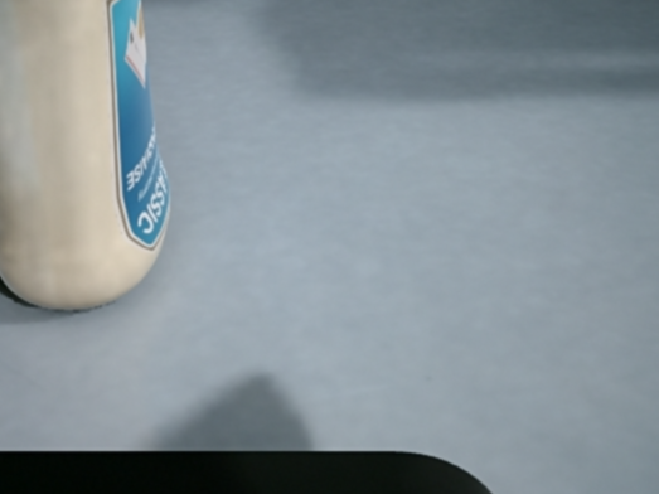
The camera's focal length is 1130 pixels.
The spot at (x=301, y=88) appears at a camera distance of 38 cm.
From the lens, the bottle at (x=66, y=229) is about 26 cm away.
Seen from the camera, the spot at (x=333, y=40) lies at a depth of 41 cm.
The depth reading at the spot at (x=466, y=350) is 27 cm.
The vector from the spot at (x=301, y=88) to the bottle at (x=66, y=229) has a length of 14 cm.
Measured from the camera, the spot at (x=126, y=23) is 25 cm away.
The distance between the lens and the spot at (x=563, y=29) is 42 cm.
